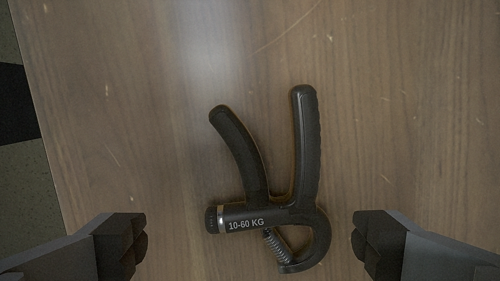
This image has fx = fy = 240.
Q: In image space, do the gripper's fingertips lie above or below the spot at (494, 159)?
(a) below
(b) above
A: (a) below
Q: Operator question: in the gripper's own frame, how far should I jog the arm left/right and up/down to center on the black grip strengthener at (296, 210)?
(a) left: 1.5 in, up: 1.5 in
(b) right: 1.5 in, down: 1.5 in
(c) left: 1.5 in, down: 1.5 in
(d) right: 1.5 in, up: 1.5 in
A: (b) right: 1.5 in, down: 1.5 in
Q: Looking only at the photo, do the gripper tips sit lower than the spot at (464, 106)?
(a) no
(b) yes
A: (b) yes
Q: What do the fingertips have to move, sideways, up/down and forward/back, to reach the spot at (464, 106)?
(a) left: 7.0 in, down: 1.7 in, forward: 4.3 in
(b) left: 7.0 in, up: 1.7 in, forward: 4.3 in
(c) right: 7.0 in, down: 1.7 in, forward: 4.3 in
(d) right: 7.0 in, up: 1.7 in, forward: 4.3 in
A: (d) right: 7.0 in, up: 1.7 in, forward: 4.3 in
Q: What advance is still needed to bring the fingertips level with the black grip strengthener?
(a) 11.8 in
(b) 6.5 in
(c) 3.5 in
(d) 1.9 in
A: (c) 3.5 in
